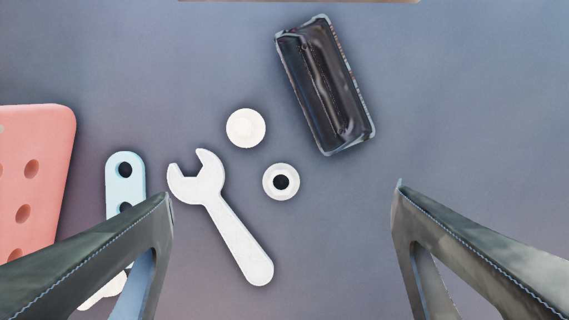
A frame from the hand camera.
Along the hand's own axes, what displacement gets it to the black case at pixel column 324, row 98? right 3.5cm; down 4.2cm; forward 19.9cm
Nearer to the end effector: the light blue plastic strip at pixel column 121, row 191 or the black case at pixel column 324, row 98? the black case
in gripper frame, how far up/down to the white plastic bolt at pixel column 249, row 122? down 4.7cm
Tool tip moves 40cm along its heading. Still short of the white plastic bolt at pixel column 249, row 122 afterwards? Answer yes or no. no
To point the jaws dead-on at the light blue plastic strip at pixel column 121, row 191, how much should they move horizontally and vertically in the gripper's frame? left 14.0cm; down 11.1cm
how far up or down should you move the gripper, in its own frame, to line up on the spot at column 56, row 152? down 7.4cm
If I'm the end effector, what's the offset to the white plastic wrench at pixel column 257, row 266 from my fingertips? left 2.3cm; down 16.8cm; forward 12.4cm
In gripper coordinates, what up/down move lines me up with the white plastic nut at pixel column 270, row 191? down 11.3cm
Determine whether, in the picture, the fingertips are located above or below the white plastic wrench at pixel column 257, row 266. above
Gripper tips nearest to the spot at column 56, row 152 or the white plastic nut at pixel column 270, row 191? the white plastic nut at pixel column 270, row 191
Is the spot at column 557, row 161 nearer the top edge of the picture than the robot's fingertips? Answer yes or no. yes
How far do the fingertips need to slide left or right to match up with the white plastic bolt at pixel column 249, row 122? left 2.6cm
